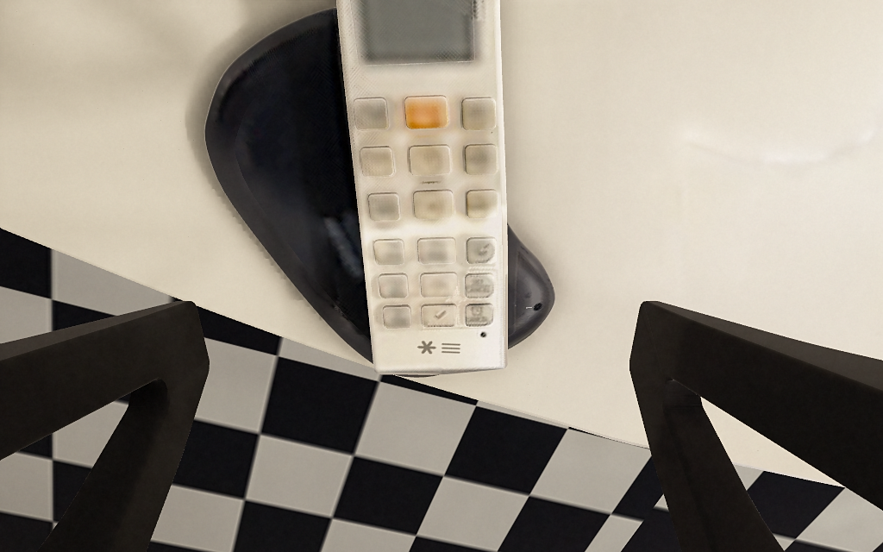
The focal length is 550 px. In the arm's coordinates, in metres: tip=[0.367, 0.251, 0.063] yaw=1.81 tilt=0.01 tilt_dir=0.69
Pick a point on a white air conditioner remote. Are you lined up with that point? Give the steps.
White air conditioner remote: at (421, 302)
Spot straight below the gripper: (426, 195)
Offset right in the picture ≈ -0.002 m
Offset up in the picture ≈ -0.037 m
Picture right, in the arm's axes = (cos(yaw), sin(yaw)) = (cos(1.81), sin(1.81)) = (-0.237, 0.972)
Picture up, in the arm's axes = (-sin(yaw), cos(yaw)) = (-0.972, -0.237)
Move = offset right × picture right + offset up × picture up = -0.002 × (-0.237, 0.972) + (-0.037) × (-0.972, -0.237) = (0.036, 0.007) m
New position = tip + move = (0.367, 0.251) + (0.036, 0.007) = (0.403, 0.258) m
Length of the move = √(0.036² + 0.007²) = 0.037 m
Lined up (within 0.02 m)? 0.037 ≥ 0.02, so no
